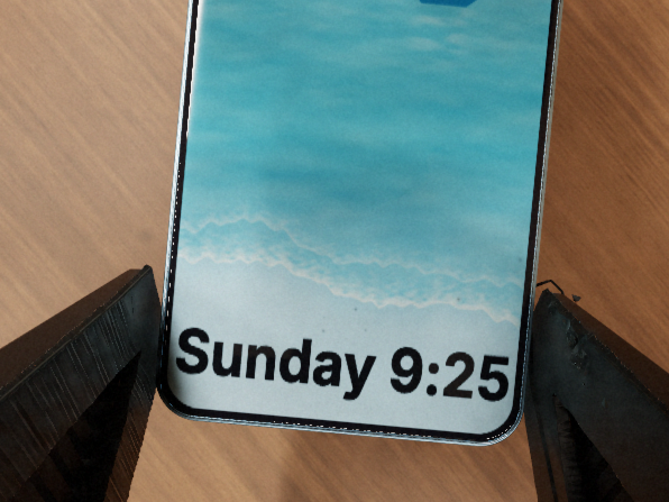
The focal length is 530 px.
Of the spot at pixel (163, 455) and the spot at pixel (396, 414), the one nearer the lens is the spot at pixel (396, 414).
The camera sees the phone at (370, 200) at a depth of 0.100 m.
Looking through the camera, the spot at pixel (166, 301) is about 0.100 m away.
